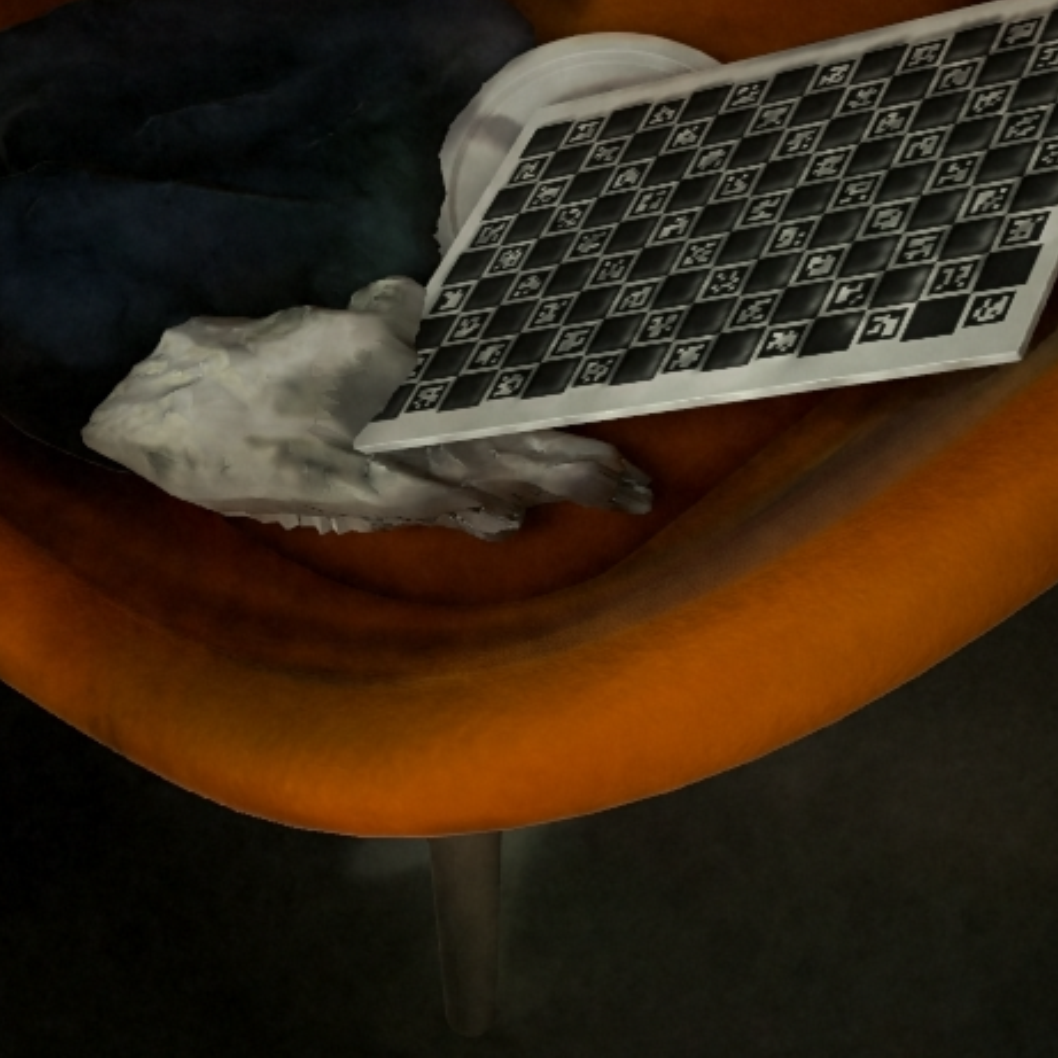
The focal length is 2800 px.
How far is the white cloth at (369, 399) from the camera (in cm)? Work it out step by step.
Actual size ≈ 9.8 cm
Edges: (364, 531), (374, 282)
Apparent size = √((374 − 364)² + (531 − 282)²) = 249 px
Depth = focal length × actual size / apparent size = 2800 × 9.8 / 249 = 110.2 cm
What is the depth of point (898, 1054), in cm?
148.5
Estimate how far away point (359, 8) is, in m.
1.167
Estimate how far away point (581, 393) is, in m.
1.002
